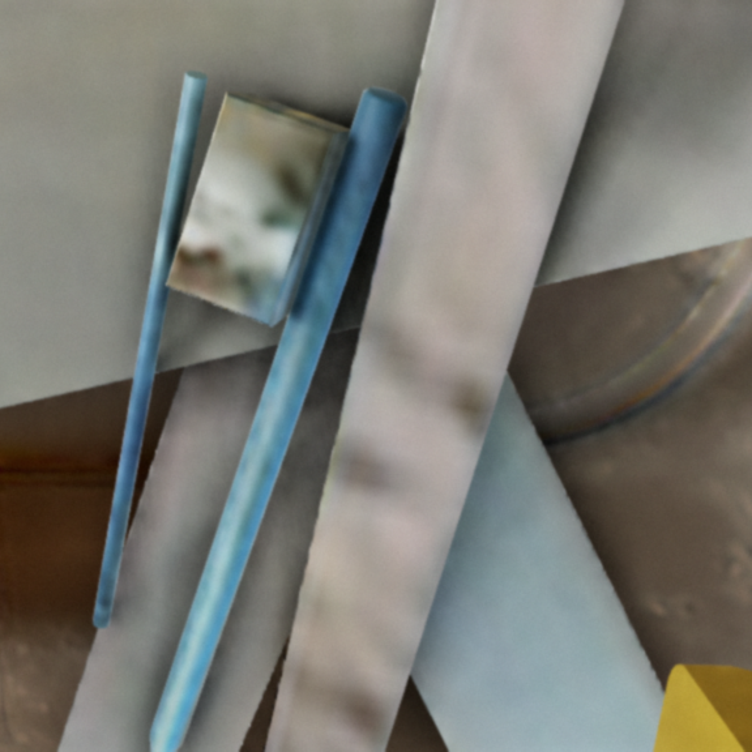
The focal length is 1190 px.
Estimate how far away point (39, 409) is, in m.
0.281
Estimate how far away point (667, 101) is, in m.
0.190
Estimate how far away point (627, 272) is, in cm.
26.4
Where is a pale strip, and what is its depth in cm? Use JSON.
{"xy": [532, 62], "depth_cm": 17.4}
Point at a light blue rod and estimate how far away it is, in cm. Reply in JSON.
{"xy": [199, 653], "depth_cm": 23.8}
